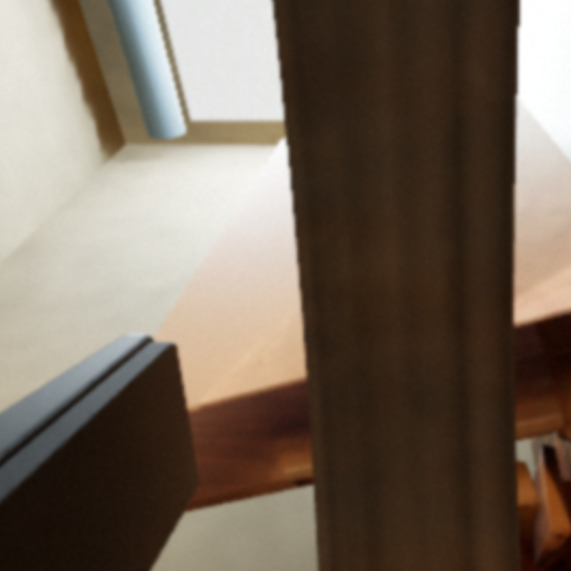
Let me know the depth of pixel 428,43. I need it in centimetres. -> approximately 5.0 cm
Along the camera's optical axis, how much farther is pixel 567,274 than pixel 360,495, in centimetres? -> approximately 101.2 cm
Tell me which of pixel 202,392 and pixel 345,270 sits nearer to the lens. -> pixel 345,270
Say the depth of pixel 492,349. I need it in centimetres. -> approximately 5.2 cm
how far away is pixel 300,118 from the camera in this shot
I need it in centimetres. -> approximately 5.4 cm
